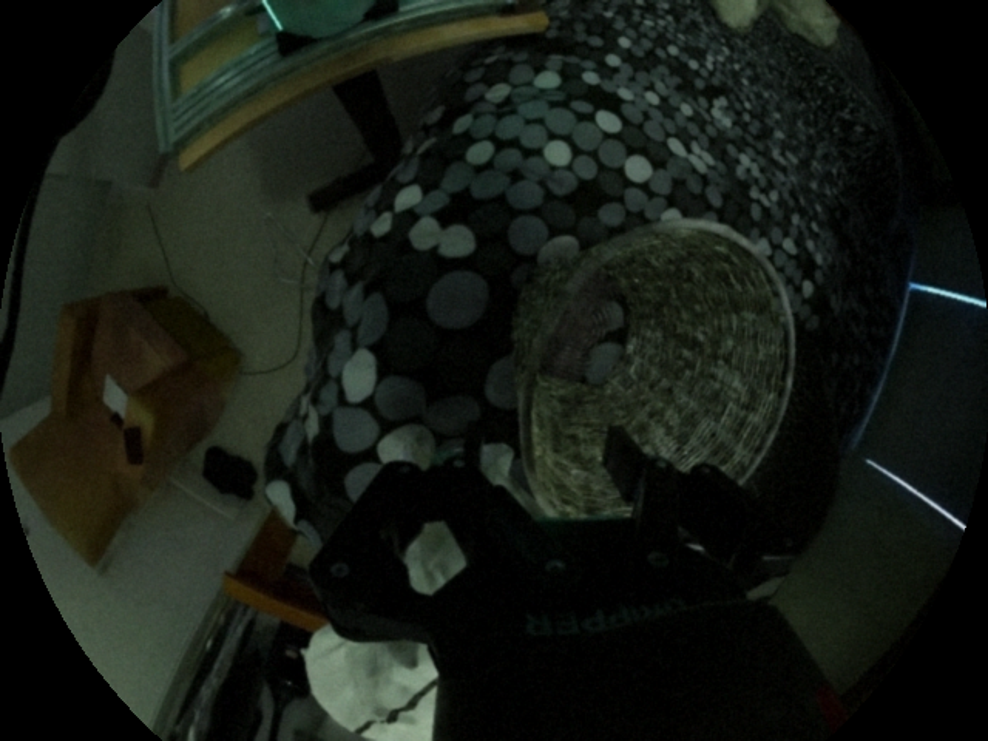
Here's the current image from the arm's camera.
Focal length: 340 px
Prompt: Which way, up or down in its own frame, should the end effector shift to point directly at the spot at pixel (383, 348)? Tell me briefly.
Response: It's down.

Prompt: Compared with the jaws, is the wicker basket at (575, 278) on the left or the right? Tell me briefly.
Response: Right, no doubt.

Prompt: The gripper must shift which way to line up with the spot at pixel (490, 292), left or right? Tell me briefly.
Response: The answer is left.

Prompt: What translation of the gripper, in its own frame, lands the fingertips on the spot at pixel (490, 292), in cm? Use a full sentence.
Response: Move the gripper 2.7 cm to the left, 5.4 cm up and 31.1 cm forward.

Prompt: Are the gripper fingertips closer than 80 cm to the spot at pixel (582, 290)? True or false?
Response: true

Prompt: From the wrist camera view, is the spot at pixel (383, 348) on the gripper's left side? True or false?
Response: true

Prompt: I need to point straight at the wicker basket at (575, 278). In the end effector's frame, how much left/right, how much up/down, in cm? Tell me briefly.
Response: You'd move 2.2 cm to the right and 7.7 cm up.

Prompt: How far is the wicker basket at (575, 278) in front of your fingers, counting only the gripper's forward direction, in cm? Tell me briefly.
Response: Approx. 4.1 cm.

